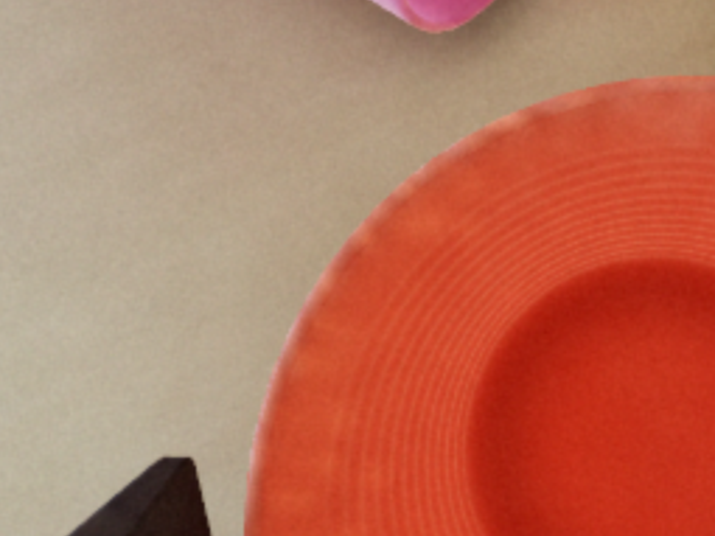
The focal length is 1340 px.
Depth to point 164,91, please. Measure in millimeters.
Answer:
214 millimeters
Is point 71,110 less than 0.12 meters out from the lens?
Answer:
no
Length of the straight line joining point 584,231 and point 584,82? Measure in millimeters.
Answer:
46 millimeters
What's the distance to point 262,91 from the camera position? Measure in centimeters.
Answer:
21.1 centimeters
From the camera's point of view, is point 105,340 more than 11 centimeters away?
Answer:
yes
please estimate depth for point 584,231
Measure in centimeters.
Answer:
16.3 centimeters
